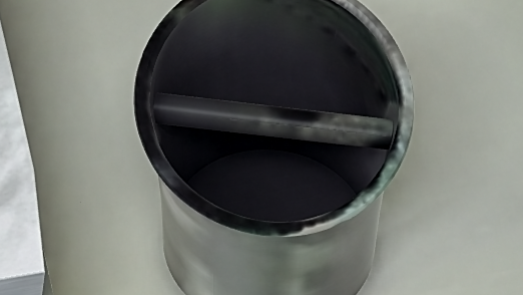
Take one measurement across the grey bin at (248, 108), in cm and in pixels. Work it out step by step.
Actual size ~ 16.4 cm
Opposite edges: (158, 174), (413, 119)
Size in pixels = sqrt((413 - 158)**2 + (174 - 119)**2) = 261 px
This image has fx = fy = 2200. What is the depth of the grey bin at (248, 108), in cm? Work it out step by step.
Depth = focal length * actual size / size in pixels = 2200 * 16.4 / 261 = 138.2 cm
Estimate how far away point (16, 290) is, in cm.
133.1
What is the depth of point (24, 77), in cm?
157.4
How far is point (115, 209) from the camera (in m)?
1.51
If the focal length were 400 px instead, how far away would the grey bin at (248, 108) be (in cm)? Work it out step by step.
Depth = focal length * actual size / size in pixels = 400 * 16.4 / 261 = 25.1 cm
